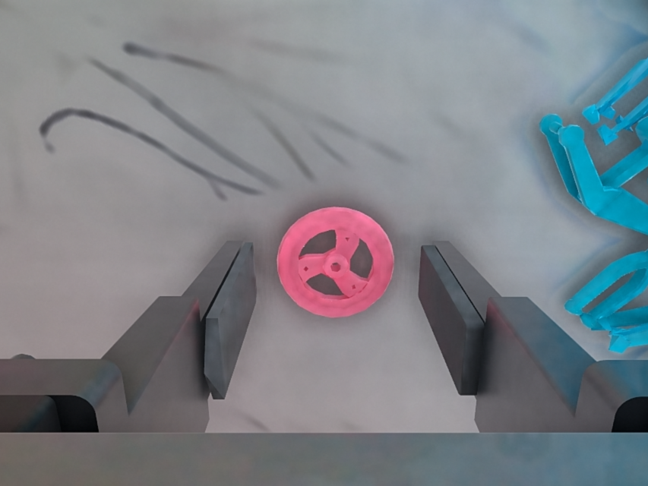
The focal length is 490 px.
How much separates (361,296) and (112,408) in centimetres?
8.7

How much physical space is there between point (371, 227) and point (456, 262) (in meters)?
0.025

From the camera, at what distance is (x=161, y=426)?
0.204 ft

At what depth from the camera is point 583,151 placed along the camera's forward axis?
10.6cm

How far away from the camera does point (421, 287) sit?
4.70 inches

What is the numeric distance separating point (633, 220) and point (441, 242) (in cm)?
4.7

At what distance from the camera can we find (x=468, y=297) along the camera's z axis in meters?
0.090

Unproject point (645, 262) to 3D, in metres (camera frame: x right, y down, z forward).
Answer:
(0.081, 0.005, 0.123)

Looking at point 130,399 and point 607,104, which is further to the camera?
point 607,104

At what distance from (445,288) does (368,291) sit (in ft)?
0.118

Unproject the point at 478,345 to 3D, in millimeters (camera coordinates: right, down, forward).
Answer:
(26, 17, 82)

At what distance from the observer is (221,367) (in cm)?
8.4

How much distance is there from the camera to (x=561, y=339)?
6.6 centimetres

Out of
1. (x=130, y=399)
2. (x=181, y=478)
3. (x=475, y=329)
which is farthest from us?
(x=475, y=329)

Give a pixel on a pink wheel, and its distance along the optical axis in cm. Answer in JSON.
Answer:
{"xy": [292, 272], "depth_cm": 12.7}

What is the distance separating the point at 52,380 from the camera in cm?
4.6

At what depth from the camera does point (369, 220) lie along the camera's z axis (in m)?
0.123

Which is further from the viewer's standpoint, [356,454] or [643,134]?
[643,134]
